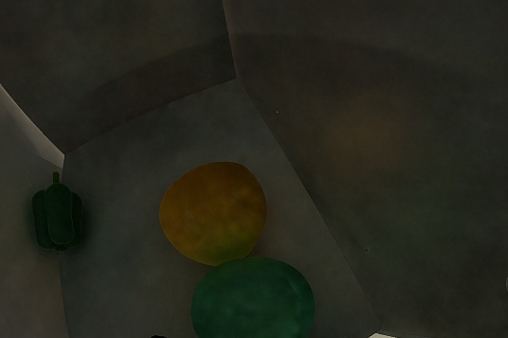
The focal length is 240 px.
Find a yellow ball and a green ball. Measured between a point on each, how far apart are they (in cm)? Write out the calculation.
Yellow ball: at (205, 204), depth ~ 11.7 cm
Green ball: at (225, 311), depth ~ 8.7 cm
Offset across the image ~ 4.3 cm
Depth offset = 11.7 - 8.7 = 3.0 cm
Straight-line distance = sqrt(offset across the image**2 + depth offset**2) = sqrt(4.3**2 + 3.0**2) = 5.2 cm
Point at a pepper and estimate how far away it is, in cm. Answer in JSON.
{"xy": [60, 221], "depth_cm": 14.5}
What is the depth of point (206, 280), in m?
0.102
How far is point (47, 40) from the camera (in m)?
0.132
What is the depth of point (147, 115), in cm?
24.8
